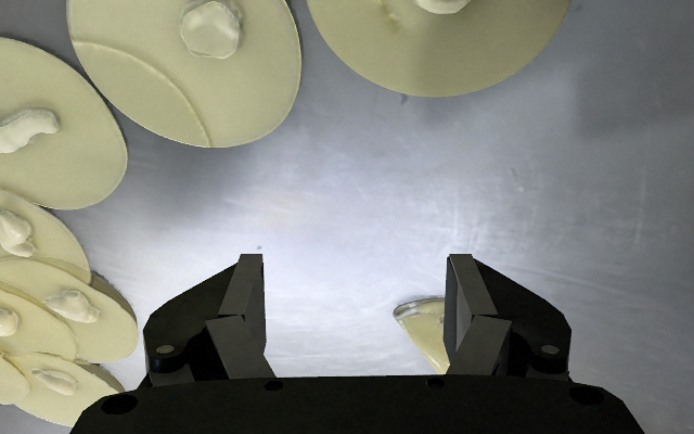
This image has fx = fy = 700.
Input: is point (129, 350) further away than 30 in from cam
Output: no
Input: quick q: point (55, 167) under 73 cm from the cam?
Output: yes
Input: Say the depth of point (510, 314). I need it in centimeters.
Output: 16.0 cm
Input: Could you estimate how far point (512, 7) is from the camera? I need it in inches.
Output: 9.1 in
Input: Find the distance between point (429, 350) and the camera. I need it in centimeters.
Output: 34.9 cm
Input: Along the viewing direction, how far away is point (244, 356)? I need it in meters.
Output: 0.140 m
